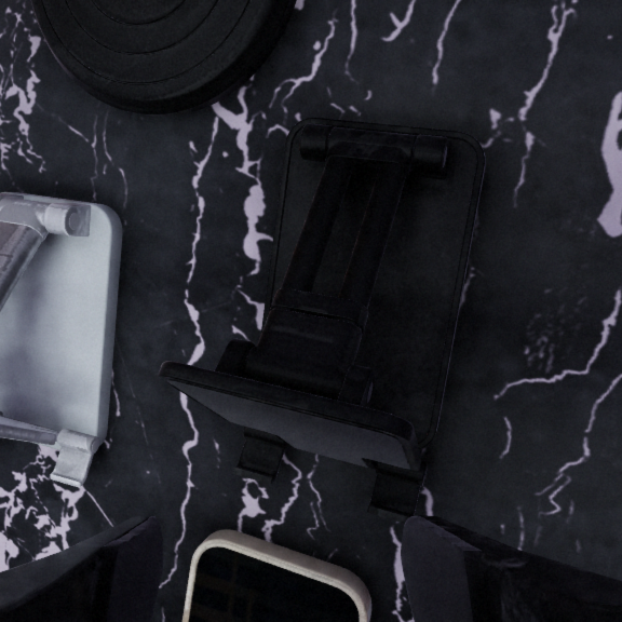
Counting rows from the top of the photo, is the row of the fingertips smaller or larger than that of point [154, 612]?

smaller

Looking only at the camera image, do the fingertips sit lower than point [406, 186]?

yes

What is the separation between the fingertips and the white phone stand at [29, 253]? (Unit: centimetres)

17.3

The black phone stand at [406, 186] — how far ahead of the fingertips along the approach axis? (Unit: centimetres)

13.0

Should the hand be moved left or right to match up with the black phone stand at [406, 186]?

right

